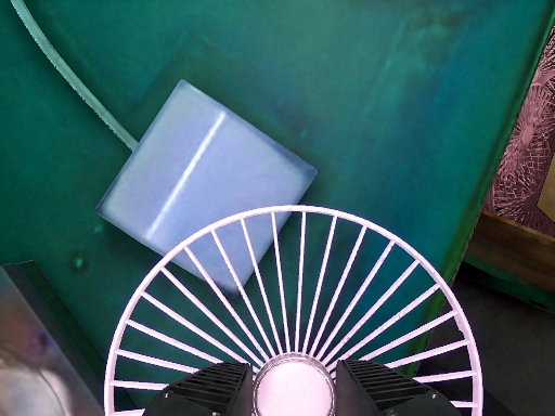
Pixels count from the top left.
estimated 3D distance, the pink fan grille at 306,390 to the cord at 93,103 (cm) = 18.2
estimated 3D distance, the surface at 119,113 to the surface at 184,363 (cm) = 14.2
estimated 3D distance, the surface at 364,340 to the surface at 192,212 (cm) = 10.4
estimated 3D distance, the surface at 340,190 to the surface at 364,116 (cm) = 4.3
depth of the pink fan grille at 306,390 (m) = 0.171
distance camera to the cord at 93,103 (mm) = 252
